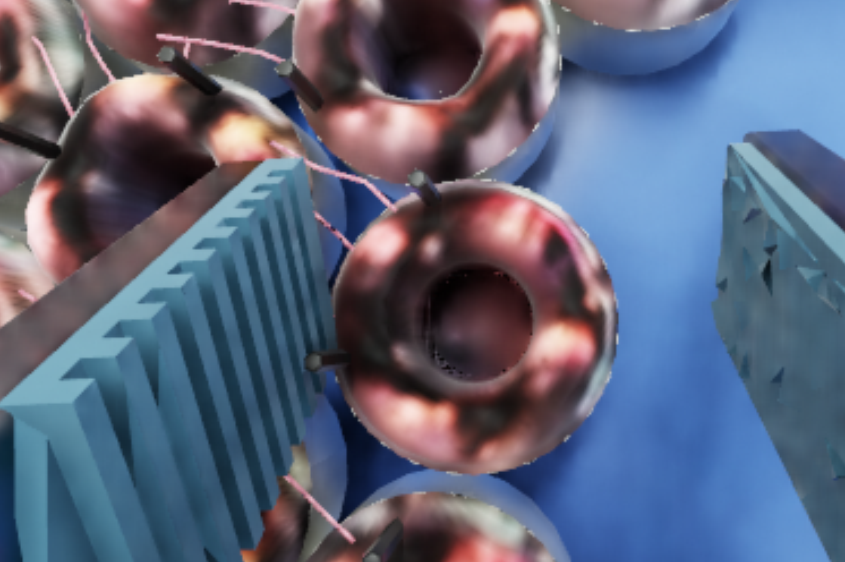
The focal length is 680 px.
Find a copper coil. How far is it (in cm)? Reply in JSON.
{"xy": [504, 345], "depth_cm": 9.7}
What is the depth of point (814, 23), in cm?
10.9
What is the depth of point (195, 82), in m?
0.082
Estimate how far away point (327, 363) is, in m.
0.070
